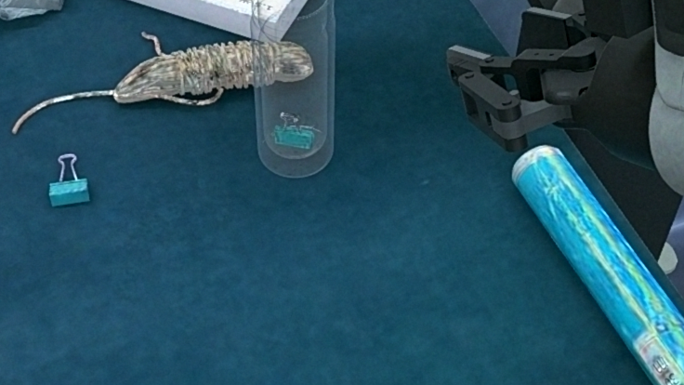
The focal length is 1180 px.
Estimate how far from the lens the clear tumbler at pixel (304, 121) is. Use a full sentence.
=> Relative to the camera, the clear tumbler at pixel (304, 121) sits at a depth of 963 mm.
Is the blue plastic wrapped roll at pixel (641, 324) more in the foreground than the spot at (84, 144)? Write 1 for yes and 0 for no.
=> 1
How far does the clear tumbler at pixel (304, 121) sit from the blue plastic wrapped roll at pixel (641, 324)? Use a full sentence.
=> As the crow flies, the blue plastic wrapped roll at pixel (641, 324) to the clear tumbler at pixel (304, 121) is 304 mm.
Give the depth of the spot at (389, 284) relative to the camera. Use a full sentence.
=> Relative to the camera, the spot at (389, 284) sits at a depth of 955 mm.
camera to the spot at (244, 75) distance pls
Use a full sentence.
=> In camera coordinates, the spot at (244, 75) has a depth of 1061 mm.
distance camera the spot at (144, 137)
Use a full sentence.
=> Relative to the camera, the spot at (144, 137) sits at a depth of 1049 mm.
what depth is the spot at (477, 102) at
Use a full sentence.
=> The camera is separated from the spot at (477, 102) by 611 mm.
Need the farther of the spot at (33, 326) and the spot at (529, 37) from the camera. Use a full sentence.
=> Between the spot at (33, 326) and the spot at (529, 37), the more distant from the lens is the spot at (33, 326).
